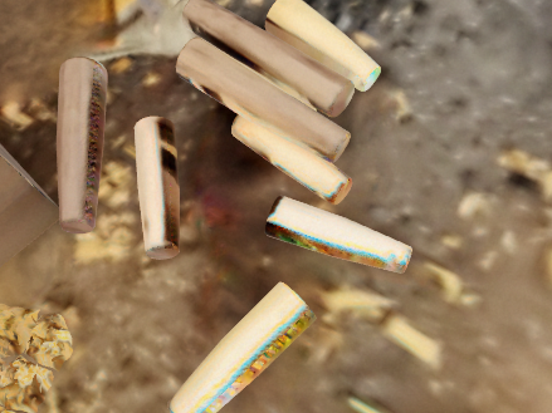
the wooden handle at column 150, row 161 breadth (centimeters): 4.2
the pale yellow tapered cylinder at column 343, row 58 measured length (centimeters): 13.8
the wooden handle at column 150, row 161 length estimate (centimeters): 15.5
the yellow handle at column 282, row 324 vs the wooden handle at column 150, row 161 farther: wooden handle
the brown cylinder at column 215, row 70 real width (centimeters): 4.5
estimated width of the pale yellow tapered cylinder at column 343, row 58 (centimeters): 4.2
